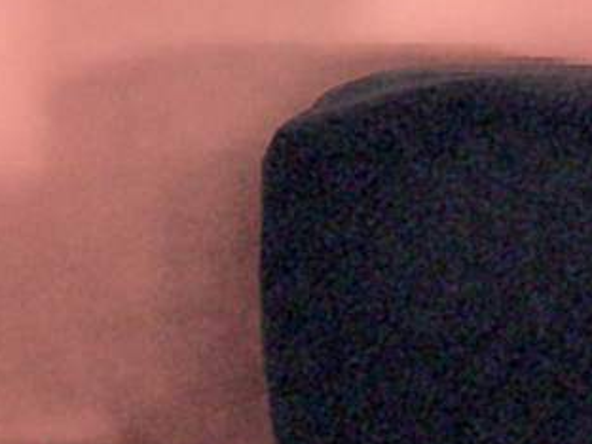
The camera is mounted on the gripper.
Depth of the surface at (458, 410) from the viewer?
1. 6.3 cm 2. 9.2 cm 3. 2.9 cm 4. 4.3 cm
2
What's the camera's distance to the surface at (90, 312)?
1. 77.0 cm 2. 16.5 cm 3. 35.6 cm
2
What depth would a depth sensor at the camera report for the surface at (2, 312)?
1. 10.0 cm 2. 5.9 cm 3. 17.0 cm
3
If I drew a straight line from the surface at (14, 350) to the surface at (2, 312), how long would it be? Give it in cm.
1.1 cm
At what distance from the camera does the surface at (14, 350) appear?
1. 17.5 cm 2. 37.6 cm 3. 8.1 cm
1
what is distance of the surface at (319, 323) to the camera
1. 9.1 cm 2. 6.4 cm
1
